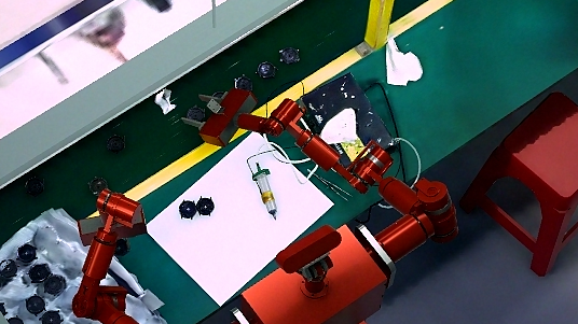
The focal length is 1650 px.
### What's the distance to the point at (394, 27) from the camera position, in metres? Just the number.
4.66

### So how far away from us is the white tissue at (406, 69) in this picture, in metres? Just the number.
4.59

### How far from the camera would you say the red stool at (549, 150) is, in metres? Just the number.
4.83

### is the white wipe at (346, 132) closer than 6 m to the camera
yes

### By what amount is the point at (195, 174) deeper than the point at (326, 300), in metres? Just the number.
0.61

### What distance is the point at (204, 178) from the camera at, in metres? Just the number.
4.45

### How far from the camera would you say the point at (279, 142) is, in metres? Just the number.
4.50

